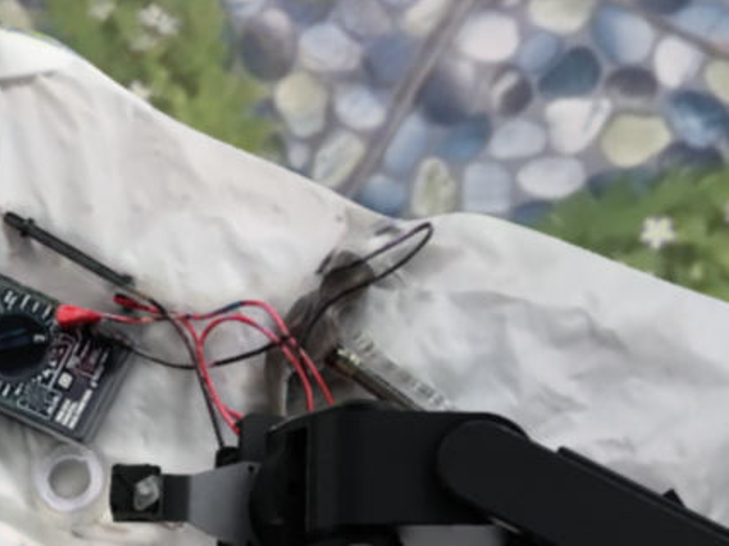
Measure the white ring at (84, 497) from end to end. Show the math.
Physical span ≈ 3.8 cm
Opposite edges: (69, 445), (69, 511)
Apparent span = 511 - 445 = 66 px
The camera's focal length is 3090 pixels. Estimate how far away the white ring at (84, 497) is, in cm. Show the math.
Depth = focal length × physical span / apparent span = 3090 × 3.8 / 66 = 177.9 cm
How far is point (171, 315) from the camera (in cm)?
177.0
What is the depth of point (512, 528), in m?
1.486
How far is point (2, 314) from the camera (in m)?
1.781
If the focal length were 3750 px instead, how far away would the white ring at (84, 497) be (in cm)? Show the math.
Depth = focal length × physical span / apparent span = 3750 × 3.8 / 66 = 215.9 cm
